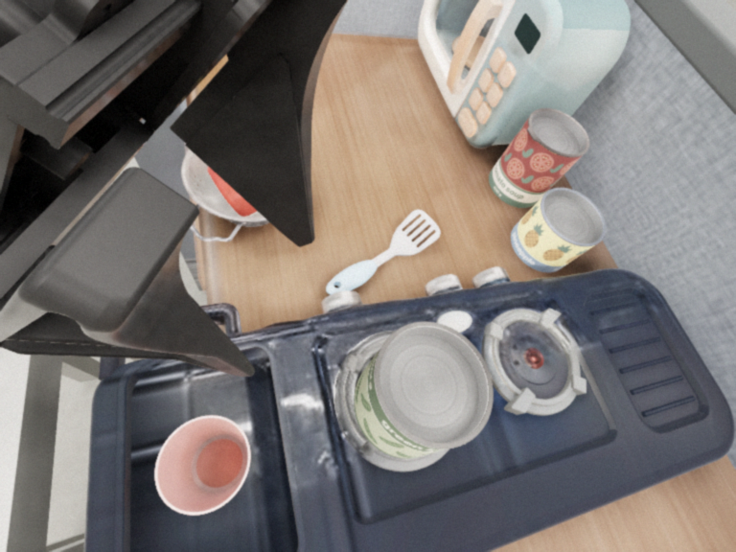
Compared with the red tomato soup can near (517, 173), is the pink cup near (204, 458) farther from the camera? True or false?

False.

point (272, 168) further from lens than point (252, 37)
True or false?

True.

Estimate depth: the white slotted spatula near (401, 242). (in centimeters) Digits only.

34.3

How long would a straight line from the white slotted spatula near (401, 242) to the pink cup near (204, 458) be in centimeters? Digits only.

22.6

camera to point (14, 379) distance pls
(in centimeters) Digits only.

23.5

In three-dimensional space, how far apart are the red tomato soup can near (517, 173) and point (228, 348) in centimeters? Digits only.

33.6

